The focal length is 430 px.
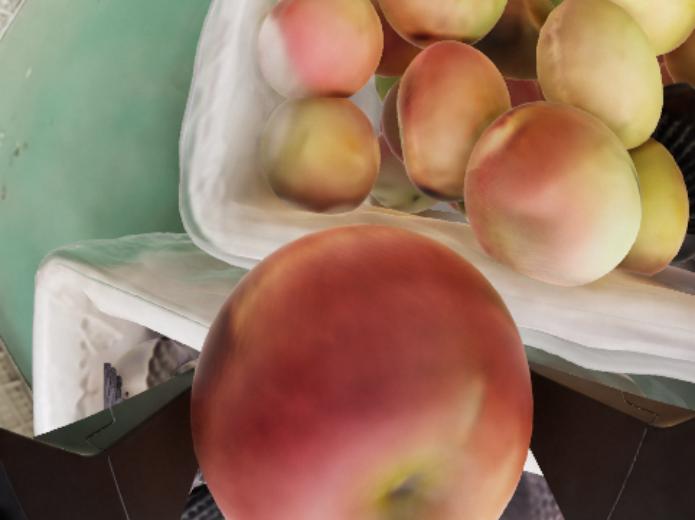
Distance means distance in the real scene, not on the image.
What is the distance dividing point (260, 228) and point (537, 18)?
20.7cm

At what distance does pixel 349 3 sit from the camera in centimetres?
19.0

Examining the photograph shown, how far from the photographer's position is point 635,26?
14.4cm

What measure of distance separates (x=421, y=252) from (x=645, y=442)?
5.7cm

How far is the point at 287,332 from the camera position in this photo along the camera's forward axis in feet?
0.23

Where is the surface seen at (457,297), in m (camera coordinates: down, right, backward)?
(0.007, 0.020, -0.077)

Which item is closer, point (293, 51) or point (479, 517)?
point (479, 517)

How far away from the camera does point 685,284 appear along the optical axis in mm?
192

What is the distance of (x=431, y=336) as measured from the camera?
69 mm

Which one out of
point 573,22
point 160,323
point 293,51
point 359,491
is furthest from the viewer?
point 160,323

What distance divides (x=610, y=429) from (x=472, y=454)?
1.17 inches

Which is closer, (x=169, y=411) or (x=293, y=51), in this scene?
(x=169, y=411)

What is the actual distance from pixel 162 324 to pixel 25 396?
0.72 m

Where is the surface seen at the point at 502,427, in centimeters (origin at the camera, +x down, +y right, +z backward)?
(2.9, 2.8, -7.0)

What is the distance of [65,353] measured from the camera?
0.926 feet

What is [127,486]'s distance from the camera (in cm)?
5.8

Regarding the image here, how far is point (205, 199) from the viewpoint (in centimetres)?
20.4
